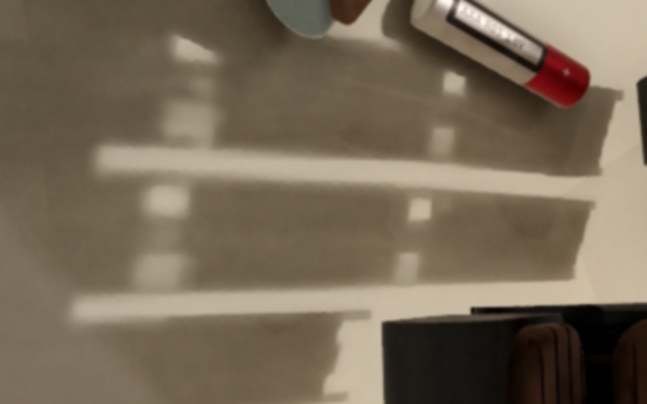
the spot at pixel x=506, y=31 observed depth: 110 millimeters.
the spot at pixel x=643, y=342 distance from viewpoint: 52 millimeters.
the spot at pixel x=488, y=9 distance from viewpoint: 109 millimeters.
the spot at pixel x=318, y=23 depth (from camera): 91 millimeters.
